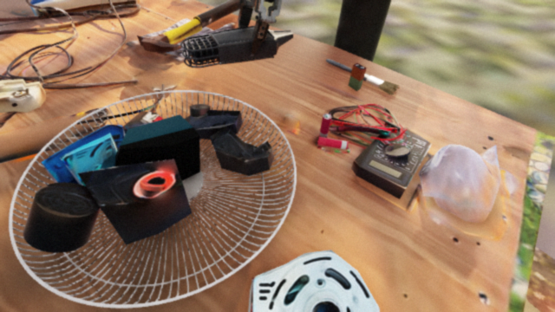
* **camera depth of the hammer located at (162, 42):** 26.4 inches
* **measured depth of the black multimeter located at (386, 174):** 16.8 inches
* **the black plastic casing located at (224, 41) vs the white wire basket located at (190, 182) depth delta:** 3.1 inches
